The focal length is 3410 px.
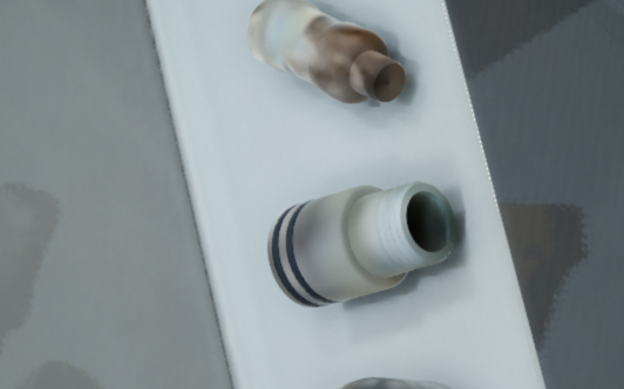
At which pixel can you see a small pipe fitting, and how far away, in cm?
(323,258), 82.4 cm

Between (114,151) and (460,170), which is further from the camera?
(114,151)

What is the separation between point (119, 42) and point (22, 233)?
76mm

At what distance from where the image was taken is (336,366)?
2.799ft

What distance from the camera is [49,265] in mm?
854

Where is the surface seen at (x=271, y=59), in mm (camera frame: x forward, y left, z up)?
(858, 10, 34)

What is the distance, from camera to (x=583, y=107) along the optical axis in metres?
0.860

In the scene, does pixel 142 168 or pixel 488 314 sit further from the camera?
pixel 142 168

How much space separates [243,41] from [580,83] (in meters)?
0.091

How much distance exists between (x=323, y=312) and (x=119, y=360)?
53 millimetres

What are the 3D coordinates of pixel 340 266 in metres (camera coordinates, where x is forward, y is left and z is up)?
(0.821, -0.007, -0.017)

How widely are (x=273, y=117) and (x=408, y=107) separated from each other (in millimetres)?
49

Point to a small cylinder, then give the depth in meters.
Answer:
[344, 73], 0.837 meters

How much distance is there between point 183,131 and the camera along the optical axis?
0.904 m

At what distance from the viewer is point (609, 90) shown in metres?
0.871

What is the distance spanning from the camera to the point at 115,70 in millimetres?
901

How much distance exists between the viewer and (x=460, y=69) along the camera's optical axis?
0.833 metres

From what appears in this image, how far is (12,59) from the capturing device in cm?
87.7

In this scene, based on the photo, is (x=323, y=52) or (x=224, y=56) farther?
(x=224, y=56)
